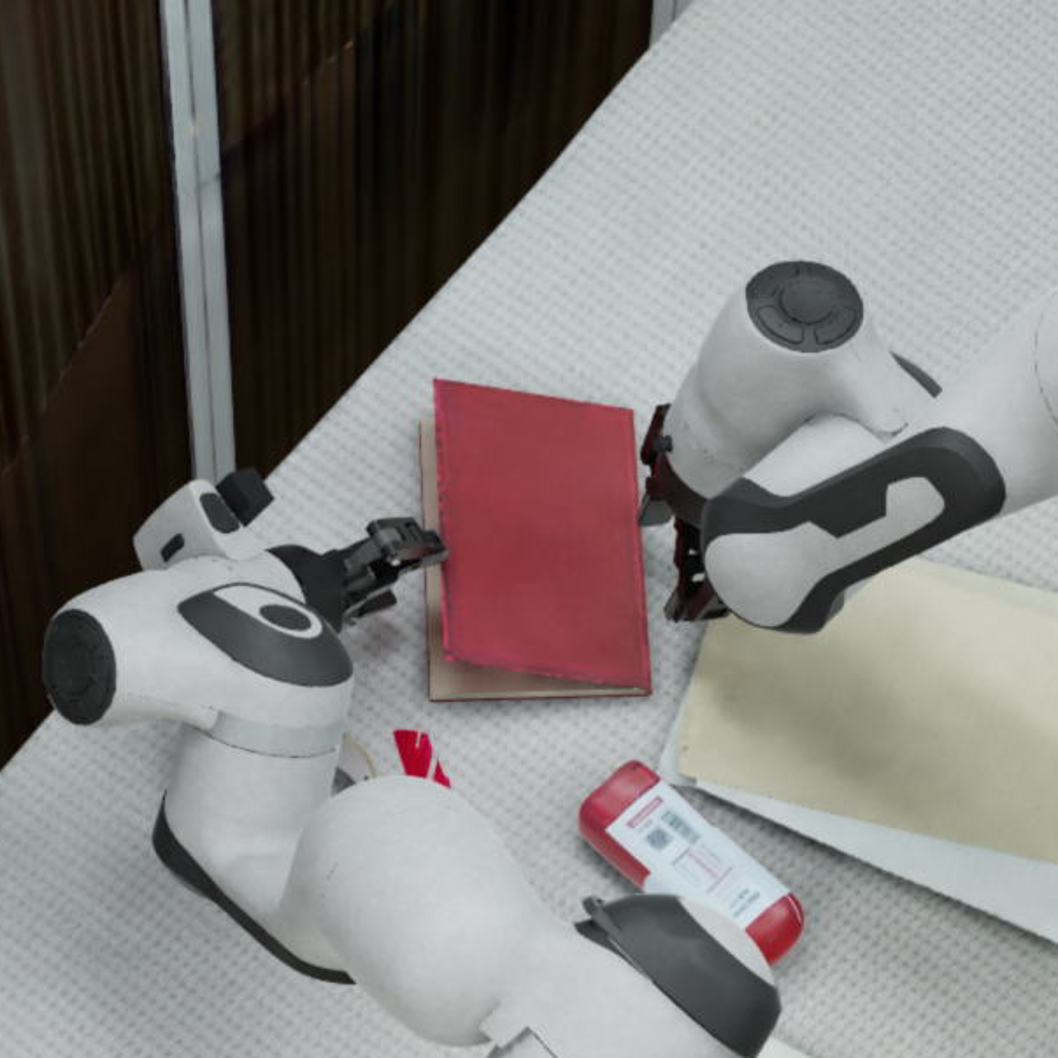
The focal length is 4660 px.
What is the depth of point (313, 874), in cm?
253.7
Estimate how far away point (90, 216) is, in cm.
316.6
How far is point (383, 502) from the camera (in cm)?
310.5
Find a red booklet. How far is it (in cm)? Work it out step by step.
Pixel: (569, 569)
Opposite edges: (529, 393), (540, 698)
Size in pixels = sqrt((540 - 529)^2 + (698 - 393)^2) = 305 px
Physical size: about 21.2 cm
Depth = focal length * physical size / size in pixels = 4660 * 21.2 / 305 = 323.9 cm
